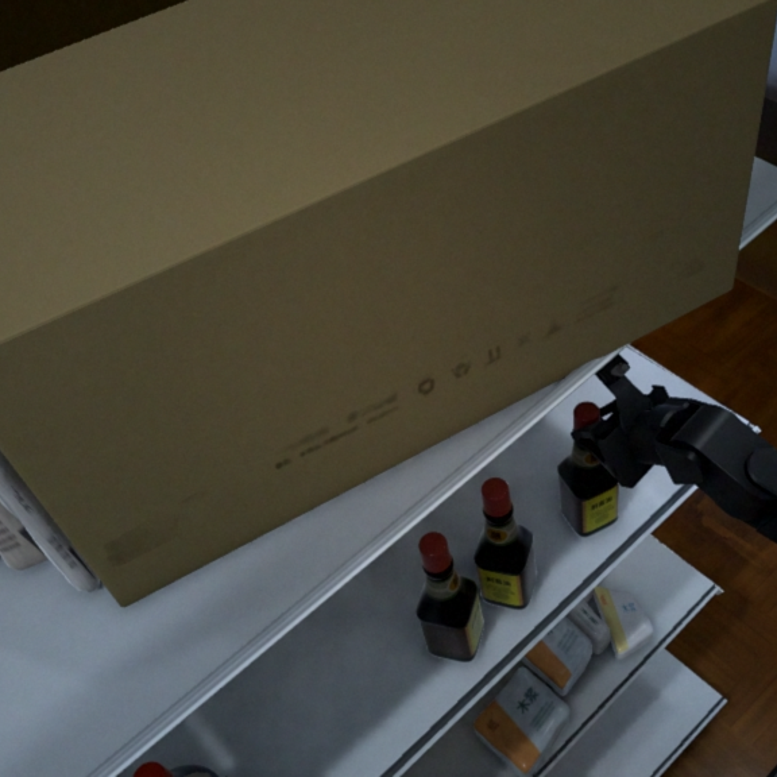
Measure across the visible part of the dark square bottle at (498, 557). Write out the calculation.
Physical span ≈ 7.2 cm
Opposite edges: (473, 560), (533, 554)
Span in the image = √((533 − 473)² + (560 − 554)²) = 60 px
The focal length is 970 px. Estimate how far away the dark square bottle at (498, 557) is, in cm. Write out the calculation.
Depth = focal length × physical span / span in the image = 970 × 7.2 / 60 = 116.4 cm
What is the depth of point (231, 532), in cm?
76.6
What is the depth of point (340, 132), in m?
0.639
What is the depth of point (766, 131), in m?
2.323
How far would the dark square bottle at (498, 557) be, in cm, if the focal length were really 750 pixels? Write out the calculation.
Depth = focal length × physical span / span in the image = 750 × 7.2 / 60 = 90.0 cm
